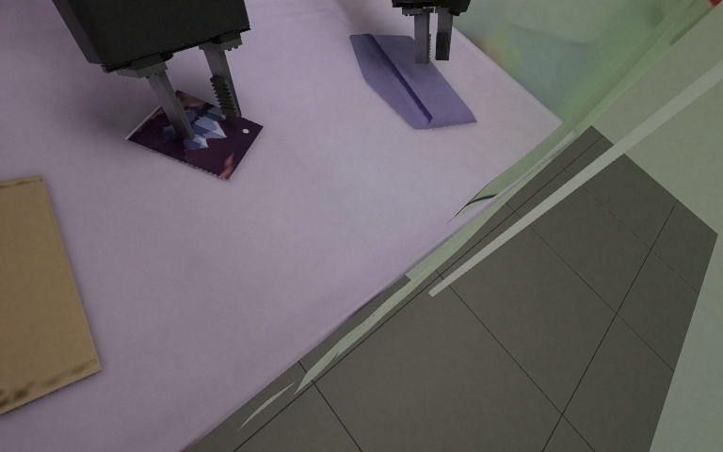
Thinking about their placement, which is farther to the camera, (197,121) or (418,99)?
(418,99)

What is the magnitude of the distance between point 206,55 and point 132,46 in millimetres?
88

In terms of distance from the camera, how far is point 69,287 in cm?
25.8

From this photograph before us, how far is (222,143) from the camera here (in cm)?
37.3

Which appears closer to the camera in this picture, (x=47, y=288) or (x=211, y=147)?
(x=47, y=288)

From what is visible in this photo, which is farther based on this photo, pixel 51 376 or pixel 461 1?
pixel 461 1

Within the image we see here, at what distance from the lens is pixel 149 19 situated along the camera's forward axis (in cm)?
26.8

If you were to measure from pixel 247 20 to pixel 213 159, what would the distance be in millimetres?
139

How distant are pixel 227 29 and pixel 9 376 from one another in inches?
12.25

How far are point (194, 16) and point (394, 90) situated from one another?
306mm

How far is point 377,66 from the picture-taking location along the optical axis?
55.2 centimetres

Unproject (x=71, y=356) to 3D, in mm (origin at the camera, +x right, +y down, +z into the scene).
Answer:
(-197, 88, 237)

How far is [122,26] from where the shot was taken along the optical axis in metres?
0.256

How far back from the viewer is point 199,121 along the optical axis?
378 mm

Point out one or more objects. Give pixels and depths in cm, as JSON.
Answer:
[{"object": "flat purple rectangle", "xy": [382, 52], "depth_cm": 58.0}]

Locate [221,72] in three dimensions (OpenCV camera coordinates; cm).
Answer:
(-13.9, -15.3, 34.6)

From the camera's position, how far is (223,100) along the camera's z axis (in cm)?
36.5

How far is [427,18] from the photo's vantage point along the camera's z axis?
1.596 ft
